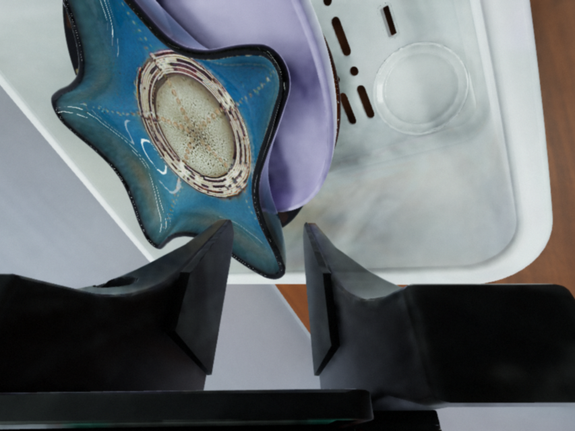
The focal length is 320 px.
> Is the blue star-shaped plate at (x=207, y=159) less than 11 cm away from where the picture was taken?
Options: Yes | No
No
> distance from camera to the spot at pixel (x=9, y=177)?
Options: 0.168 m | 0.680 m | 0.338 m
0.338 m
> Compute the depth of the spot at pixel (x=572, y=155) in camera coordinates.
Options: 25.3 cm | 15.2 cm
25.3 cm
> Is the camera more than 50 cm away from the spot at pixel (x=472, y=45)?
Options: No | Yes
No
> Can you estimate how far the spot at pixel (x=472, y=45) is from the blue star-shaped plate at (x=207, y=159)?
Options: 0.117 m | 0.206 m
0.206 m
